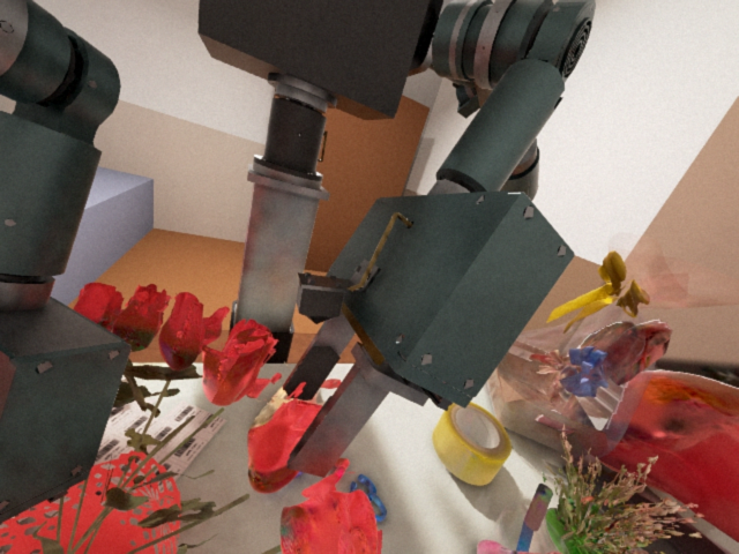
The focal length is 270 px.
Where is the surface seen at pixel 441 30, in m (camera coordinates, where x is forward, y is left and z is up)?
(0.197, -0.052, 0.178)

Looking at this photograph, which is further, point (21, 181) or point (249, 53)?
point (249, 53)

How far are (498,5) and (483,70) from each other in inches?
1.31

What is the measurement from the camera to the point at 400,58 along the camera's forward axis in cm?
46.4

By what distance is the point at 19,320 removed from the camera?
142 mm

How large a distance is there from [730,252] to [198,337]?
186.0cm

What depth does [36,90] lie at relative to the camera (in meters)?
0.13

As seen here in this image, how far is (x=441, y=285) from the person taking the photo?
0.353ft

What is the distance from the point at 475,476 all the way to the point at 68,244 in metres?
0.56

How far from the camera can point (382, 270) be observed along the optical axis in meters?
0.15

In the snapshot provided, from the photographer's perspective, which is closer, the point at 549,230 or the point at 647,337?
the point at 549,230

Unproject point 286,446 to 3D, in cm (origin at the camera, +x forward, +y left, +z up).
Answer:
(17.0, 5.1, -10.5)

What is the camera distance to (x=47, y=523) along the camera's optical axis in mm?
209

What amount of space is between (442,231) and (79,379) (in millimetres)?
193

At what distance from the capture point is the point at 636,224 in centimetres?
140.6

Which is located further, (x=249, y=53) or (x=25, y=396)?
(x=249, y=53)

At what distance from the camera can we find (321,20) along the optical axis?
405 mm
